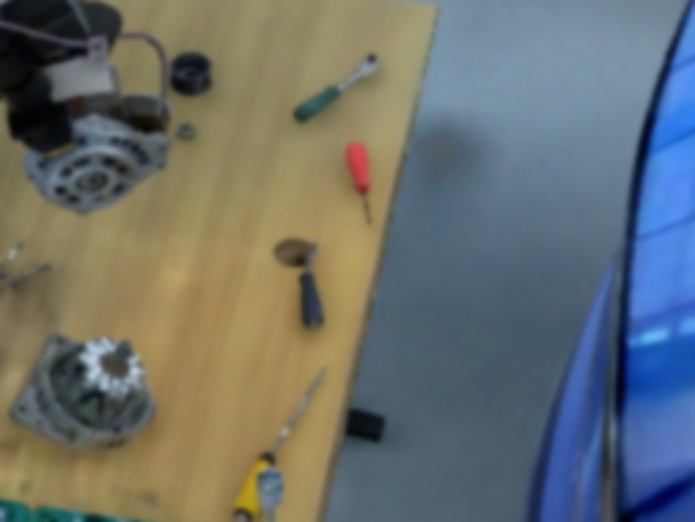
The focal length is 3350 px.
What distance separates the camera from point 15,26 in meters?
3.585

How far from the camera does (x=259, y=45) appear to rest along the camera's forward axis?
14.517 ft

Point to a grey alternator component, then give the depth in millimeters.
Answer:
(45, 413), 3859 millimeters

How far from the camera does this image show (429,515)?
4831mm

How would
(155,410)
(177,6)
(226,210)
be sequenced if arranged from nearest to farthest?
1. (155,410)
2. (226,210)
3. (177,6)

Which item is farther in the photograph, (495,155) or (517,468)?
(495,155)

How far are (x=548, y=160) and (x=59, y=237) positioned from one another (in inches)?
55.96

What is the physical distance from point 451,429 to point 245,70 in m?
0.807

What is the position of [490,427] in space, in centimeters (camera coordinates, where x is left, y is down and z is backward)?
(-21.1, 24.5, -496.0)

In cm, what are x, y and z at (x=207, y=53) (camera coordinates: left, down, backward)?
(18.5, -27.3, -440.9)

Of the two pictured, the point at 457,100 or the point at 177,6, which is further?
the point at 457,100

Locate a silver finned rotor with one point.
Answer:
(97,350)

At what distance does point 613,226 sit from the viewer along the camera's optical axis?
5282 millimetres

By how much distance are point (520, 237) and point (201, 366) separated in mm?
1346

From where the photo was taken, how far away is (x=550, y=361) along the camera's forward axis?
5.063 metres

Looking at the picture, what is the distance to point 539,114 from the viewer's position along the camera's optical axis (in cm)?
546.8

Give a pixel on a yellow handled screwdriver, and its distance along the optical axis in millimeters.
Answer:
(243,512), 3798 millimeters

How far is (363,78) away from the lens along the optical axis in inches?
172.28

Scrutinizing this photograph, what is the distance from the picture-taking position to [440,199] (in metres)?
5.312

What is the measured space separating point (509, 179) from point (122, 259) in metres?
1.347
